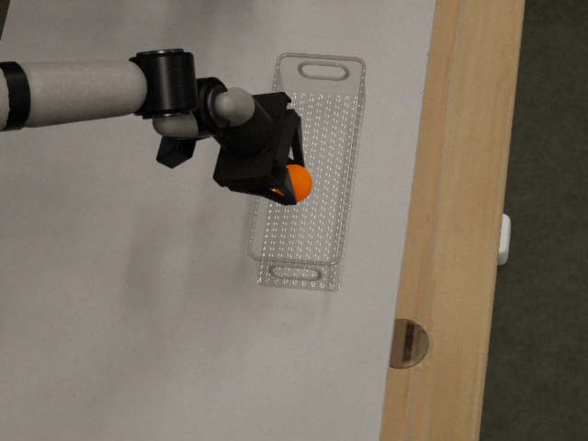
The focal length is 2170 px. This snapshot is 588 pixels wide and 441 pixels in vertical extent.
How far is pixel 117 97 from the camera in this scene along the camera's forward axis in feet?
6.651

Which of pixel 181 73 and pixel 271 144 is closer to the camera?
pixel 181 73

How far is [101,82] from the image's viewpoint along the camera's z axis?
2.018 metres

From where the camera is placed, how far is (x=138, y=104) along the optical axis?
2046mm

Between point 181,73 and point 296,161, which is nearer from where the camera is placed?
point 181,73

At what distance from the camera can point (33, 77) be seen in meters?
1.986

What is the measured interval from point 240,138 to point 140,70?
0.164 m

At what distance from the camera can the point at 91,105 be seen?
6.612ft

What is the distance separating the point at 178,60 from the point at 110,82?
72mm

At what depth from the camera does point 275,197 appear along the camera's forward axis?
2.260 m

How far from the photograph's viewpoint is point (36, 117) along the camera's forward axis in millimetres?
1992

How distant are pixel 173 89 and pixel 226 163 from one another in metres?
0.178

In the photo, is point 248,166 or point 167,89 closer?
point 167,89

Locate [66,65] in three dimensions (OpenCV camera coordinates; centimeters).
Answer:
(-21.1, -14.4, 201.1)

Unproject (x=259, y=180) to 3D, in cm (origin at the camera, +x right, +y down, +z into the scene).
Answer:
(-3.5, -4.0, 218.3)

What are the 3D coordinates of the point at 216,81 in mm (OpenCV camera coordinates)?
(-76, -136, 2116)

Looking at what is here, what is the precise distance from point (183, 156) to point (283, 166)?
0.109 m

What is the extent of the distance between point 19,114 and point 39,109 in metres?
0.020

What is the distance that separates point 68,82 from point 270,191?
0.331 meters

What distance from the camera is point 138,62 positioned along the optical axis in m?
2.053

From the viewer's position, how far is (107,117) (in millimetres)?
2042
